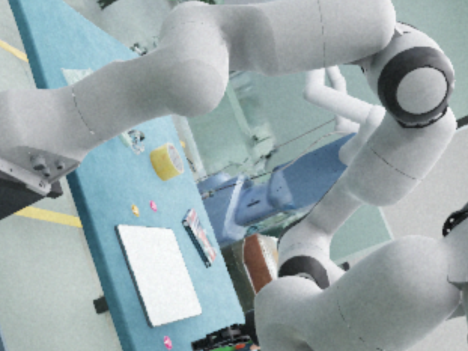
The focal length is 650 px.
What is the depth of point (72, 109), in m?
1.050
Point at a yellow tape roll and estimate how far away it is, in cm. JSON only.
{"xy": [172, 161], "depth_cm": 168.4}
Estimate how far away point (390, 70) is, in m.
0.919
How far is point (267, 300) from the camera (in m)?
0.914
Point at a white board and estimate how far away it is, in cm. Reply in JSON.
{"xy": [163, 293], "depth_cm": 142.8}
